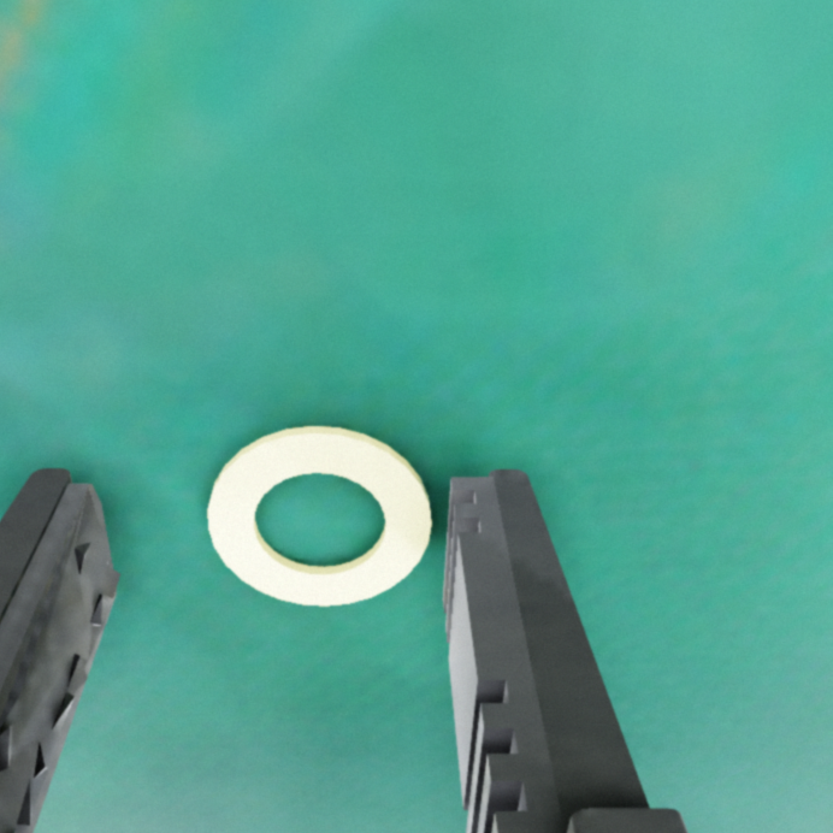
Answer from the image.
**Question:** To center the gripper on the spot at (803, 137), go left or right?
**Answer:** Right.

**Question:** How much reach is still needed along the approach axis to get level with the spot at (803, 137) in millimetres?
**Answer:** 6 mm.

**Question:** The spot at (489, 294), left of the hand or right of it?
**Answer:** Right.

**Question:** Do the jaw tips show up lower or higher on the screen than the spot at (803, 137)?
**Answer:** Lower.

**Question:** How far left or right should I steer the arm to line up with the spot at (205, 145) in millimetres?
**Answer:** 5 mm left.

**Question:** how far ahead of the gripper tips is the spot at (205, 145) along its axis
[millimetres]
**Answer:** 6 mm.

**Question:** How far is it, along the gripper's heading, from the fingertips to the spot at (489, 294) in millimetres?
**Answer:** 6 mm.

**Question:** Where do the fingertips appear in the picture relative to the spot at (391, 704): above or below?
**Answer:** Above.

